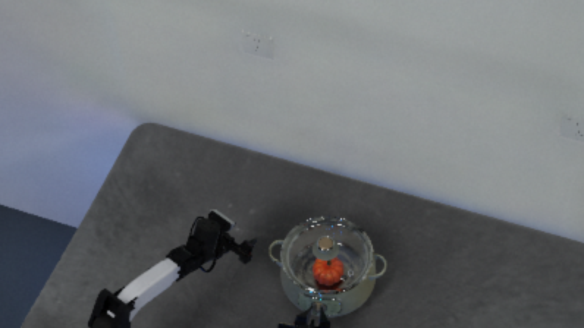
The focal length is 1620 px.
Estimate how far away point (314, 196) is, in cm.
445.7
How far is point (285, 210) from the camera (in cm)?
443.9
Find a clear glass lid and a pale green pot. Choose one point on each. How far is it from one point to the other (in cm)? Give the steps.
Clear glass lid: at (325, 240), depth ~ 414.2 cm
Pale green pot: at (327, 303), depth ~ 413.4 cm
Difference in the image plane ~ 16.1 cm
Depth difference = 414.2 - 413.4 = 0.8 cm
Straight-line distance = sqrt(difference in the image plane**2 + depth difference**2) = sqrt(16.1**2 + 0.8**2) = 16.1 cm
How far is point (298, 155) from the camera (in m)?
4.509
